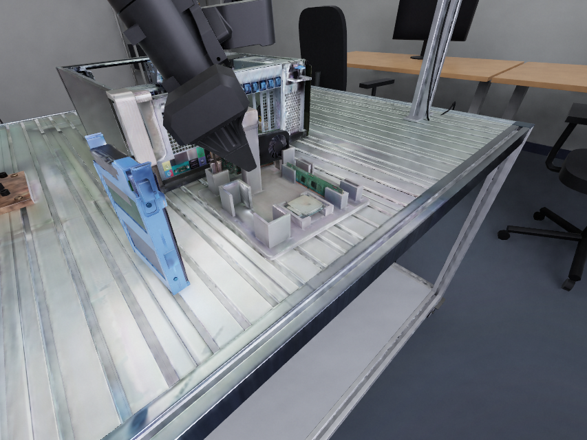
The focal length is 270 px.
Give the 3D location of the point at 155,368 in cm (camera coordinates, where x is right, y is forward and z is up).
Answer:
(-12.8, 24.2, -13.8)

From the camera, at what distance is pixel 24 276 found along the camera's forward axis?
1.067 feet

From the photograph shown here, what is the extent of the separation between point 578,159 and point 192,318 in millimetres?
1863

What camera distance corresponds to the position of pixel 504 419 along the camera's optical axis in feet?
3.10

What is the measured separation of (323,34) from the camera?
5.757 ft

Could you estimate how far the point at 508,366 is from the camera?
1082mm

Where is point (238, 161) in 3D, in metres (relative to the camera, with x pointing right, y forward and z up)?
(-0.054, 0.262, 0.057)

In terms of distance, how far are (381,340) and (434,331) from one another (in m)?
0.34

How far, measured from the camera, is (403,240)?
0.39 m

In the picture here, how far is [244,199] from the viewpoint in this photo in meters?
0.44

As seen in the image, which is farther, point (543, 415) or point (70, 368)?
point (543, 415)

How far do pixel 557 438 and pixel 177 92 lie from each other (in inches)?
54.67

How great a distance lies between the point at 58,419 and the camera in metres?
0.21

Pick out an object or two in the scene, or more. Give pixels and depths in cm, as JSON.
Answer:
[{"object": "hard drive", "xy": [143, 189], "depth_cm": 21.9}, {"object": "green ram stick", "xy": [318, 187], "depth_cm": 46.1}, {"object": "silver cpu chip", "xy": [302, 203], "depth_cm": 42.1}]

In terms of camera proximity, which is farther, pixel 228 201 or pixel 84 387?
pixel 228 201

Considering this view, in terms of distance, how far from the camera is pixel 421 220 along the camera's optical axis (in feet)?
1.40

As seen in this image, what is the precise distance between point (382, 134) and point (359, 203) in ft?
1.16

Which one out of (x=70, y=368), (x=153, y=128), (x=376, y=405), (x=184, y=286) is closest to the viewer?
(x=70, y=368)
